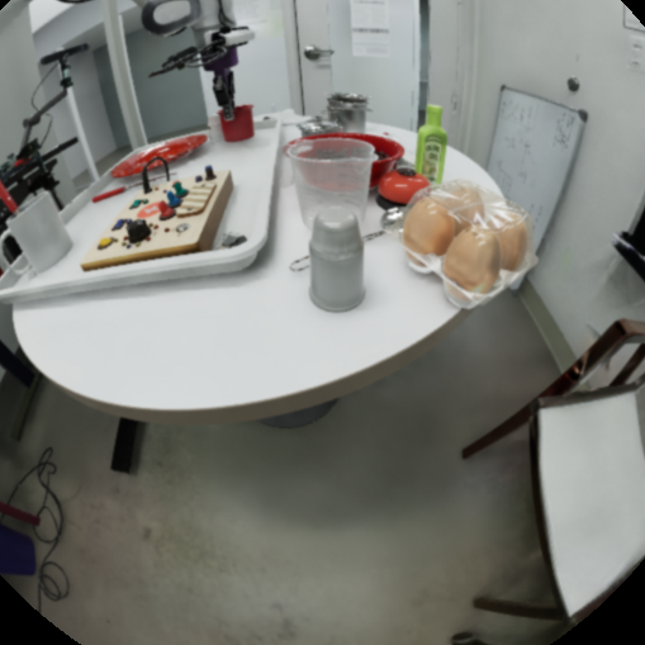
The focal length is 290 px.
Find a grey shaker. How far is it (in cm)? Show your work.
Location: (327, 289)
Edges: (337, 206), (337, 312)
Size in pixels = 312 - 206 = 106 px
Physical size ≈ 7.7 cm
Depth = focal length * physical size / size in pixels = 290 * 7.7 / 106 = 21.1 cm
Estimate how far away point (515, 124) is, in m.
0.992
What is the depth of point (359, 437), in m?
0.819
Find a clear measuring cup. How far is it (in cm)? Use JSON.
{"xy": [349, 181], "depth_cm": 24.1}
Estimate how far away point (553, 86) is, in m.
0.674
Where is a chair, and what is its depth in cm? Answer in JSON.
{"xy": [598, 440], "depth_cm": 34.9}
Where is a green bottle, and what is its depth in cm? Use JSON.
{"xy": [427, 159], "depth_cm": 34.0}
